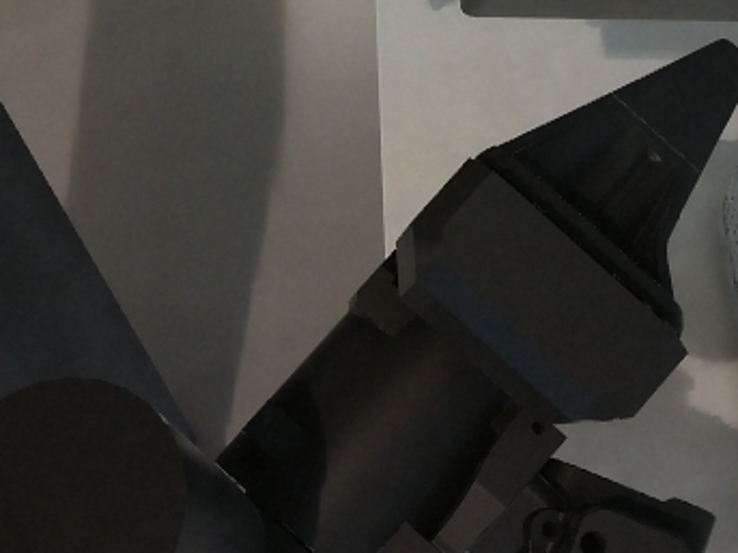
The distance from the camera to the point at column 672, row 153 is 399 millimeters.
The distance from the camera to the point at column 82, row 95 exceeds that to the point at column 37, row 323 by 600 millimeters.
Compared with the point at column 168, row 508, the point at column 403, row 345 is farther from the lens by 82 millimeters.
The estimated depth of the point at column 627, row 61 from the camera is 662 millimeters.
